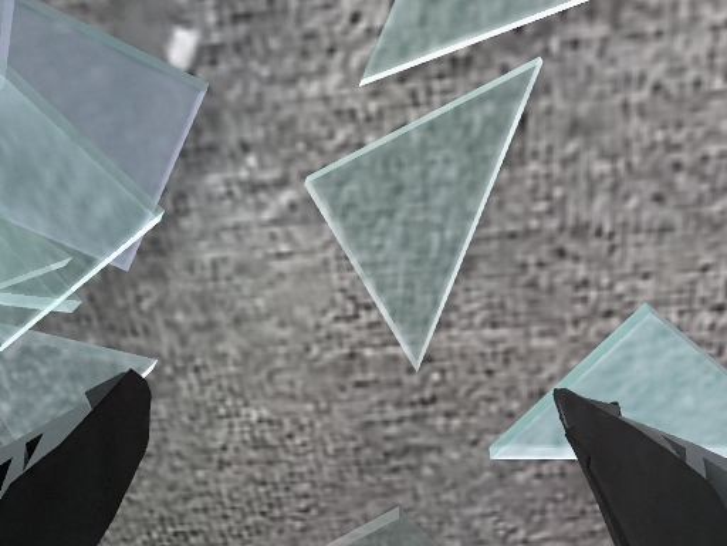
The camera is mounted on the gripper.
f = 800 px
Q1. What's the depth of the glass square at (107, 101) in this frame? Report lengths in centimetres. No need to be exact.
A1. Roughly 17cm.

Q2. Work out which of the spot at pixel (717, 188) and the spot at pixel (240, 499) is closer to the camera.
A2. The spot at pixel (717, 188).

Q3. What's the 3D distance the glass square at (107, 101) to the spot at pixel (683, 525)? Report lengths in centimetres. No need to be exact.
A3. Roughly 13cm.

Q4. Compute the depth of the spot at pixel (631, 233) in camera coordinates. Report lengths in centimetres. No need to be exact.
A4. Roughly 18cm.

